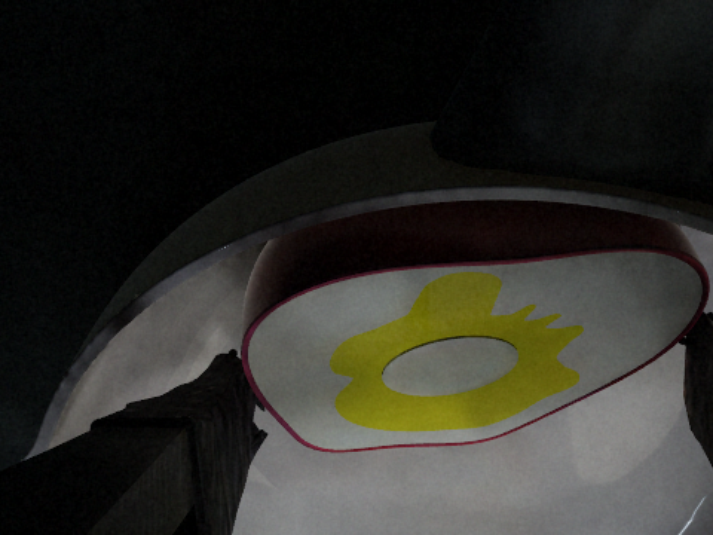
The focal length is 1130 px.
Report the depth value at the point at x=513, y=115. ~11.1 centimetres
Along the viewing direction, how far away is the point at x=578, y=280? ~12.0 centimetres
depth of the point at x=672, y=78 ~10.5 centimetres
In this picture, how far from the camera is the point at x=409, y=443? ~15.6 centimetres
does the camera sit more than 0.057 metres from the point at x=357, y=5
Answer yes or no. yes
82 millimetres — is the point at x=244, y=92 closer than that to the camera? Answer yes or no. no
